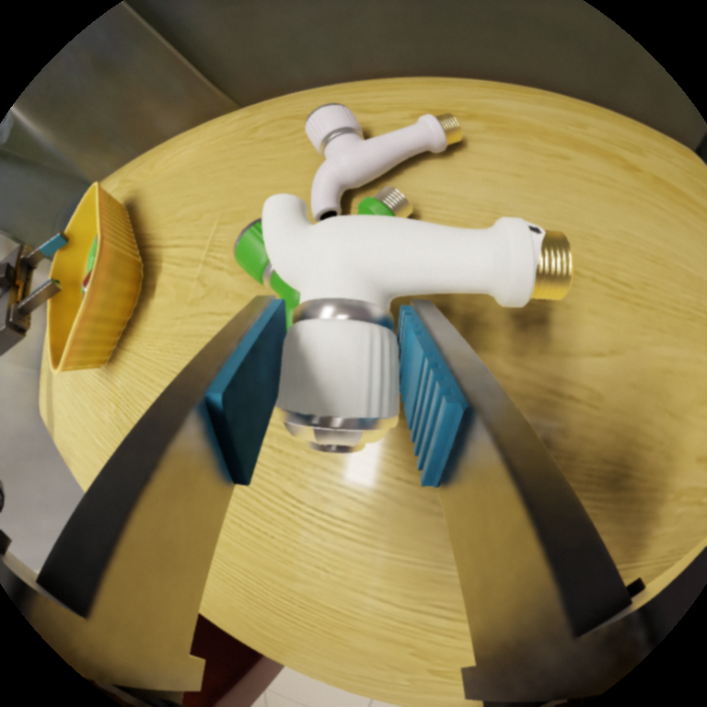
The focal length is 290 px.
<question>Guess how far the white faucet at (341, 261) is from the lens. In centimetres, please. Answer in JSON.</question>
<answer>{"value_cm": 7.4}</answer>
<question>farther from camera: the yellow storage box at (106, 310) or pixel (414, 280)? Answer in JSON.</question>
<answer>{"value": "yellow storage box at (106, 310)"}</answer>
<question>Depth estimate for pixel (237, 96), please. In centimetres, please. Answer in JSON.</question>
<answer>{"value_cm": 20.7}</answer>
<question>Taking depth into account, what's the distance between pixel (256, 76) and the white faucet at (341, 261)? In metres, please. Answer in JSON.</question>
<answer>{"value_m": 0.289}</answer>
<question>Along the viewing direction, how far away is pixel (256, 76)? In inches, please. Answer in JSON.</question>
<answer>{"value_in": 7.2}</answer>
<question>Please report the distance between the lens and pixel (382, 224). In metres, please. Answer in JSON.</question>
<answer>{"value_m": 0.073}</answer>
